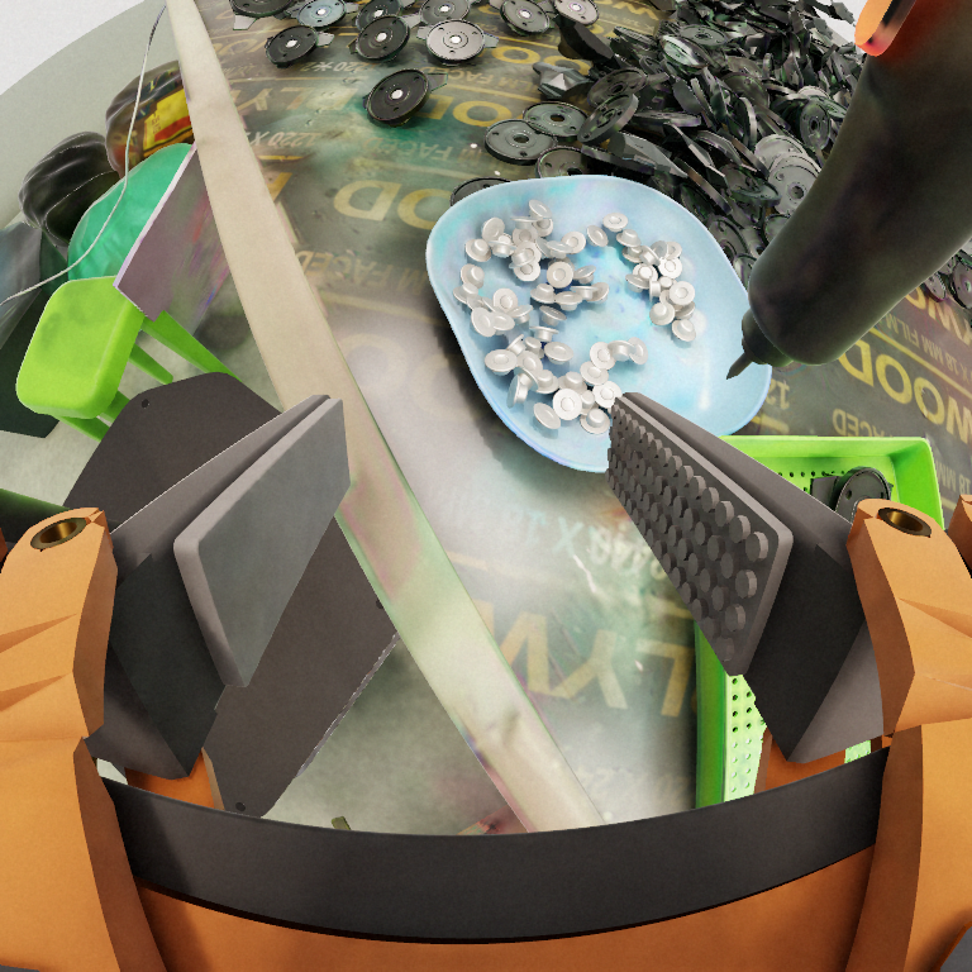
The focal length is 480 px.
What side-to-side motion aligns the claw with the spot at pixel (334, 95)? Use a full sentence. -> The TCP must translate sideways to align with the spot at pixel (334, 95), by 94 mm to the left.
What side-to-side motion aligns the claw with the silver inserts at pixel (525, 256)? Use a full sentence. -> The TCP must translate sideways to align with the silver inserts at pixel (525, 256), by 25 mm to the right.
What side-to-side motion aligns the claw with the black disc at pixel (505, 143)? Use a full sentence. -> The TCP must translate sideways to align with the black disc at pixel (505, 143), by 20 mm to the right.
What side-to-side motion aligns the claw with the spot at pixel (767, 229)? Use a full sentence. -> The TCP must translate sideways to align with the spot at pixel (767, 229), by 176 mm to the right.
What side-to-side motion aligns the claw with the spot at pixel (400, 246)? Use a full sentence. -> The TCP must translate sideways to align with the spot at pixel (400, 246), by 35 mm to the left.
